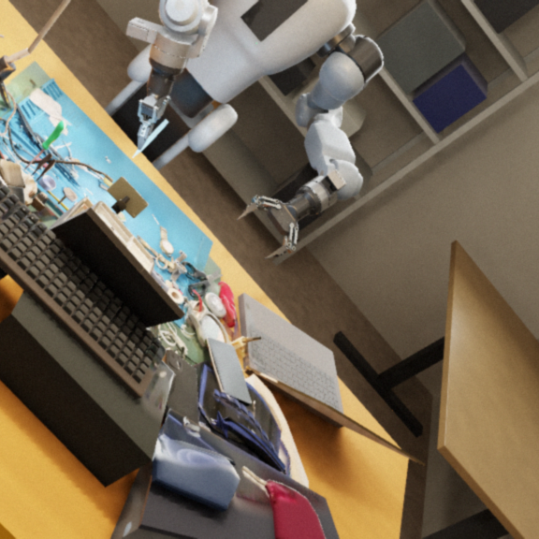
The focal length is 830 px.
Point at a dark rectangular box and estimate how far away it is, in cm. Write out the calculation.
Pixel: (70, 393)
Edge pixels: (16, 304), (155, 446)
Span in pixels = sqrt((155 - 16)^2 + (446 - 304)^2) = 199 px
Physical span ≈ 29.9 cm
Distance from the camera = focal length * physical span / span in pixels = 830 * 29.9 / 199 = 124.7 cm
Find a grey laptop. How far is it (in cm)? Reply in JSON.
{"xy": [300, 382], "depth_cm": 189.5}
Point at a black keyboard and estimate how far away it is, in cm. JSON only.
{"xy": [10, 238], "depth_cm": 124.5}
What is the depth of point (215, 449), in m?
1.423
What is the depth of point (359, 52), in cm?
186.1
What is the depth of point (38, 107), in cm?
172.2
